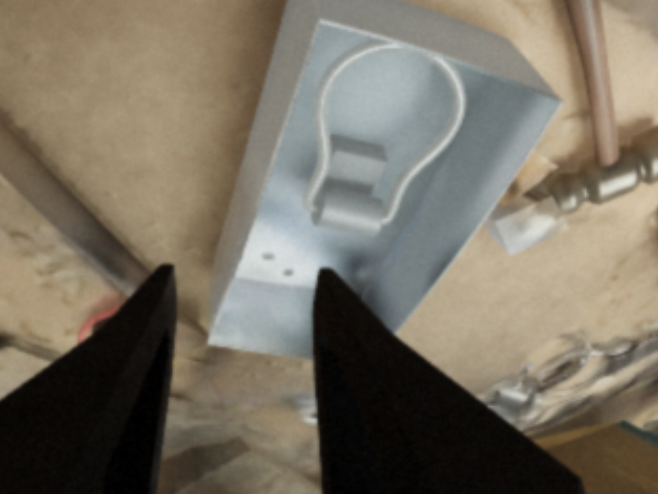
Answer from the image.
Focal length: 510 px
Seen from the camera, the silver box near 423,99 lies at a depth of 8.8 inches.
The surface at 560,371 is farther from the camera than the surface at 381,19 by 11.1 inches.
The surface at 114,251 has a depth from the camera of 10.0 inches.
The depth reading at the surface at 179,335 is 11.6 inches.
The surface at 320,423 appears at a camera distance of 4.2 inches.
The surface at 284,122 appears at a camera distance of 6.6 inches.
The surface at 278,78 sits 7.3 inches from the camera.
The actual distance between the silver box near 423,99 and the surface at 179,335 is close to 7.6 inches.
